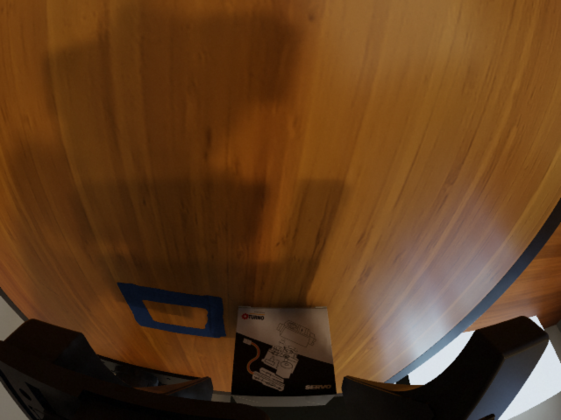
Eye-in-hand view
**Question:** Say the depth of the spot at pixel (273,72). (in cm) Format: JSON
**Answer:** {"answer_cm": 8.5}

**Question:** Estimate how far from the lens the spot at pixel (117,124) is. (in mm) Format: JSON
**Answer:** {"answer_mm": 93}

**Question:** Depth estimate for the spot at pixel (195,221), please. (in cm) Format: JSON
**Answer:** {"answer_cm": 12.6}

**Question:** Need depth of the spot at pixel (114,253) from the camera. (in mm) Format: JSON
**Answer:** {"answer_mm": 141}

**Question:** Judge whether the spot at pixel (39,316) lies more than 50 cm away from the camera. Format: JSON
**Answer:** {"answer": false}

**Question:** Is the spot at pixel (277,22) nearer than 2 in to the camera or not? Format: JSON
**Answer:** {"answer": false}

